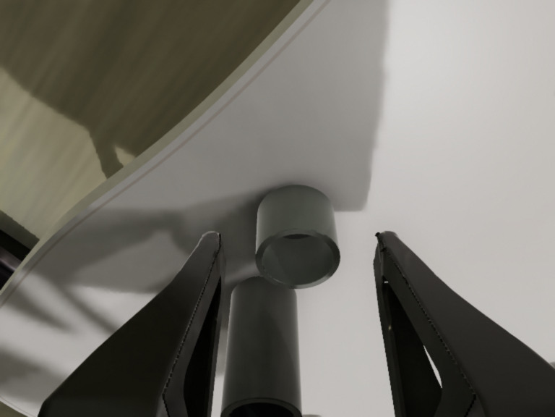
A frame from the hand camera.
the short grey pipe at [317, 255] depth (centimeters) = 16
the surface at [160, 382] depth estimate (centimeters) = 8
the surface at [259, 269] depth from viewpoint (centimeters) = 15
the surface at [188, 360] distance to camera (centimeters) = 10
point-to-point distance the surface at [188, 360]–the short grey pipe at [317, 255] (centimeters) = 7
